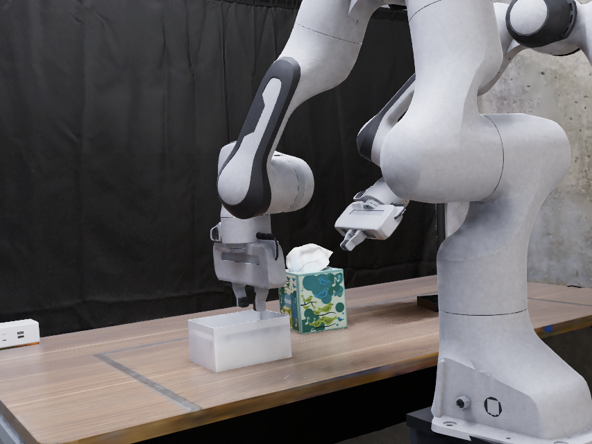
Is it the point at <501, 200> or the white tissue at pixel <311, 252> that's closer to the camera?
The point at <501, 200>.

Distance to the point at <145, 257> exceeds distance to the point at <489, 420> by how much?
Around 3.0 ft.

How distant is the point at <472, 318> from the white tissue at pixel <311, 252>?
Around 2.4 ft.

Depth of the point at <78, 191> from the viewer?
Around 5.4 ft.

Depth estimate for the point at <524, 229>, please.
Around 2.8 ft.

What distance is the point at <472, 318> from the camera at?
Around 2.8 ft.

